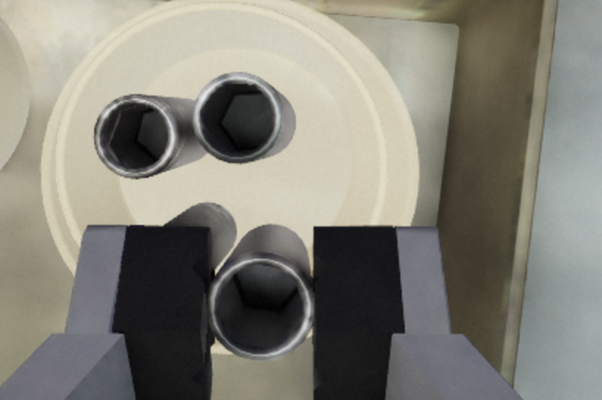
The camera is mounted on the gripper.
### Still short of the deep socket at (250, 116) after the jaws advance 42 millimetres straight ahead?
yes

